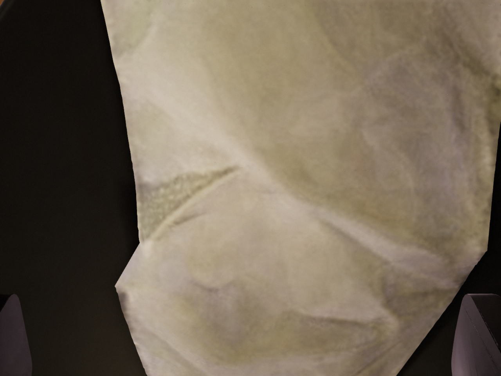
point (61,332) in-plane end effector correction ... left: 0.063 m, down: 0.057 m
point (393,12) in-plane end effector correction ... right: 0.037 m, up: 0.052 m
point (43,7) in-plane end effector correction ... left: 0.052 m, up: 0.051 m
